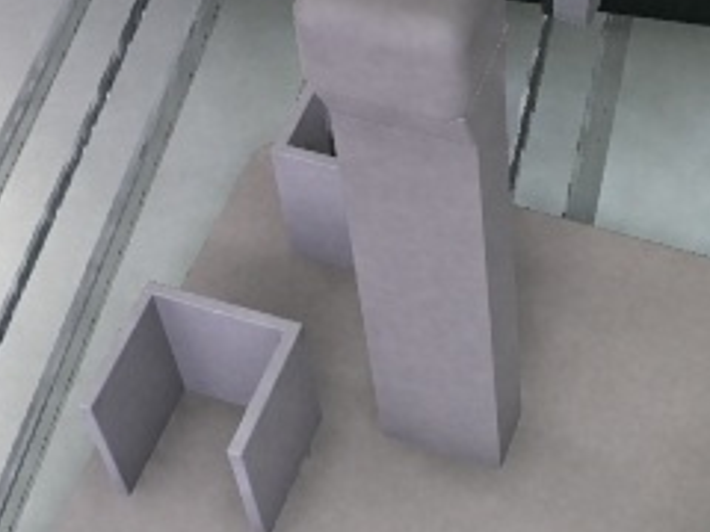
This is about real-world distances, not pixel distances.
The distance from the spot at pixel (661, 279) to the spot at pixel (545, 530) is 7.4 centimetres.
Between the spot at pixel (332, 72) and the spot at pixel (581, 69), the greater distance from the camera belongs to the spot at pixel (581, 69).
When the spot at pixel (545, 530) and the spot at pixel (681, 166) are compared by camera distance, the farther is the spot at pixel (681, 166).
